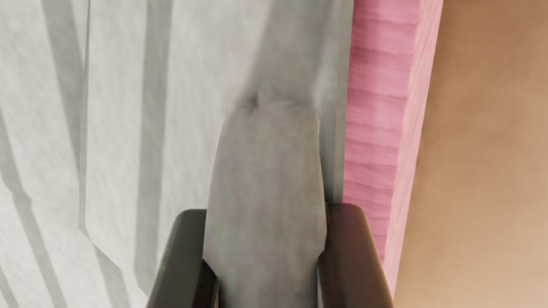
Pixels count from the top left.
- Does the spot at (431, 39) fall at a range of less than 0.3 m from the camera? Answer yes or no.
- yes
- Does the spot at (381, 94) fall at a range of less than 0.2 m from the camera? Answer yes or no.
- yes
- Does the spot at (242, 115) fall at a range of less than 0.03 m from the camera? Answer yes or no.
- no
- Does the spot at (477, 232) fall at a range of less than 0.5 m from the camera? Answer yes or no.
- yes
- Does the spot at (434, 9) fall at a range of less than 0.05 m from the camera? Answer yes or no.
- no
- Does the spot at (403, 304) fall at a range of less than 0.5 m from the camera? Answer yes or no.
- yes
